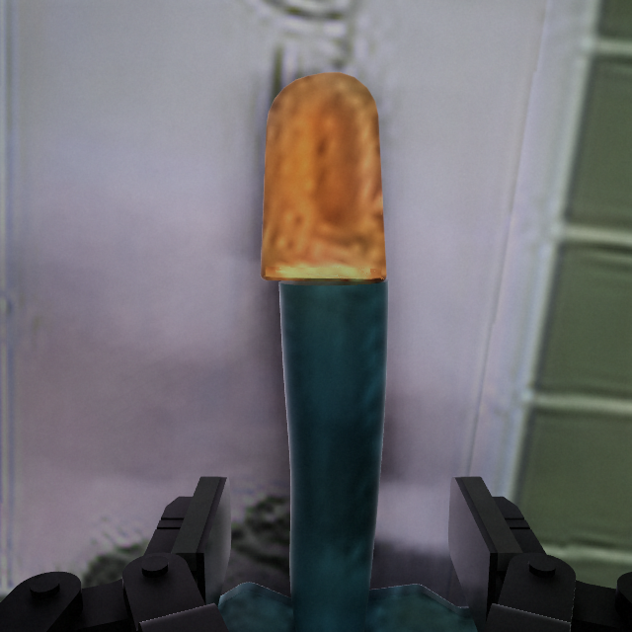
How much distance separates the camera from point <611, 240> (mm)? About 186 millimeters.
Point <510, 19> — depth (mm)? About 173 millimeters.
what depth is point <78, 361> at
[mm] About 194 millimeters.
